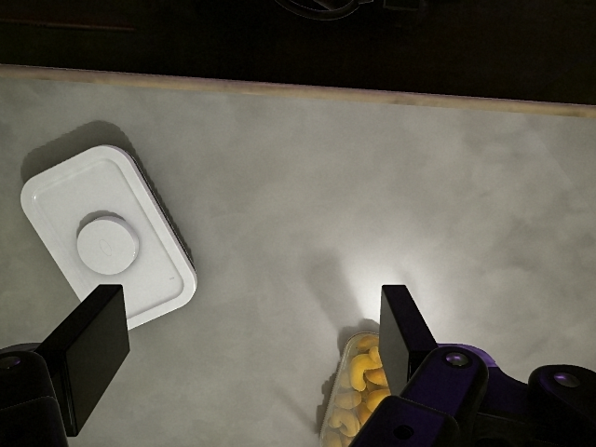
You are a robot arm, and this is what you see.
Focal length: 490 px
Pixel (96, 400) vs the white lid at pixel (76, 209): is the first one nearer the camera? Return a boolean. True
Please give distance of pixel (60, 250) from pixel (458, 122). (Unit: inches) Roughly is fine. Looks like 15 inches.
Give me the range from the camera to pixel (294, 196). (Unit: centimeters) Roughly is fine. I'd estimate 45 centimeters.
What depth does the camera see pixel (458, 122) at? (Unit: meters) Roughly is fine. Depth: 0.44 meters.
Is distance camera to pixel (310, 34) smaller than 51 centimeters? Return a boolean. False
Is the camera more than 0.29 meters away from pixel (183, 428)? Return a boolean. True
